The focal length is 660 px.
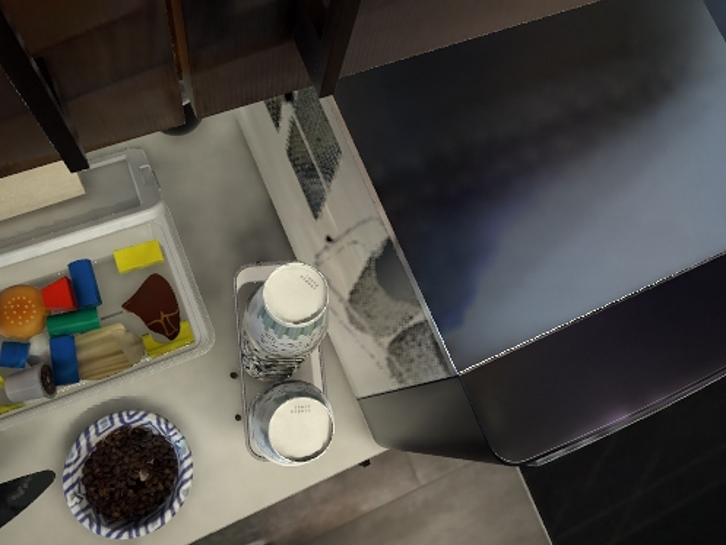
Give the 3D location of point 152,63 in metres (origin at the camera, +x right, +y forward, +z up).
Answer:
(-0.084, 0.267, 0.084)

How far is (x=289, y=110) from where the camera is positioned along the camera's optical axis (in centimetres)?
67.0

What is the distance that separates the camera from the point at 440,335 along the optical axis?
1.617 feet

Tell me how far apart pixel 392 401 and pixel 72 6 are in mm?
562

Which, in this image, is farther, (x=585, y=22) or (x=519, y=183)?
(x=585, y=22)

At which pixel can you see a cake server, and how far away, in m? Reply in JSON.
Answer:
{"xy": [6, 504], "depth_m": 0.719}

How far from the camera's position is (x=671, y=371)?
20.65 inches

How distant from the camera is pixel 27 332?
839 millimetres

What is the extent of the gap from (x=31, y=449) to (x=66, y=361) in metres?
0.12

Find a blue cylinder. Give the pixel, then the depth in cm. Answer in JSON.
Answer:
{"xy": [83, 271], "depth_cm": 85.6}

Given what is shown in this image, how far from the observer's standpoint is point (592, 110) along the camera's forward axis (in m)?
0.56

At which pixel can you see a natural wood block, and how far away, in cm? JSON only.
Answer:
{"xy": [111, 361], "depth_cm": 85.3}

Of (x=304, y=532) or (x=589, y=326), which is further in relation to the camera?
(x=304, y=532)

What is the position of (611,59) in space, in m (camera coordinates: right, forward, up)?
(0.216, 0.577, 0.185)

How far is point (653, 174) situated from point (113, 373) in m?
0.67

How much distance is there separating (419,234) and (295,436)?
0.22 m

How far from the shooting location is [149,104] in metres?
0.30

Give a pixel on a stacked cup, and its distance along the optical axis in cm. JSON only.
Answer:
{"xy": [279, 320], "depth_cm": 57.9}

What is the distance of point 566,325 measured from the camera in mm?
512

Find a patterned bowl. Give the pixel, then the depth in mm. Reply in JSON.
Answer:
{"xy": [127, 523], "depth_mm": 804}

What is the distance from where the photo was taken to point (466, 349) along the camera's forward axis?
0.49m

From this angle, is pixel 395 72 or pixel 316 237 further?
pixel 316 237
